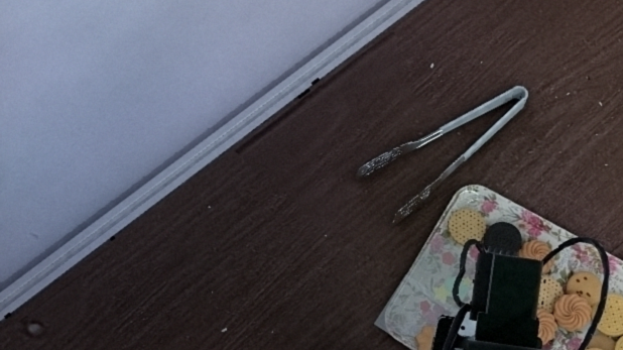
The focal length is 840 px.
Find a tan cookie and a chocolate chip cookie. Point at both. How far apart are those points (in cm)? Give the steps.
Tan cookie: pixel (466, 218), depth ≈ 101.5 cm
Chocolate chip cookie: pixel (585, 286), depth ≈ 98.6 cm
Offset across the image ≈ 15.9 cm
Depth offset = 101.5 - 98.6 = 2.9 cm
Total distance = √(offset across the image² + depth offset²) = √(15.9² + 2.9²) = 16.2 cm
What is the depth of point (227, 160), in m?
1.049
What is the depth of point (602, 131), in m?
1.068
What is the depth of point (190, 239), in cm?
101.6
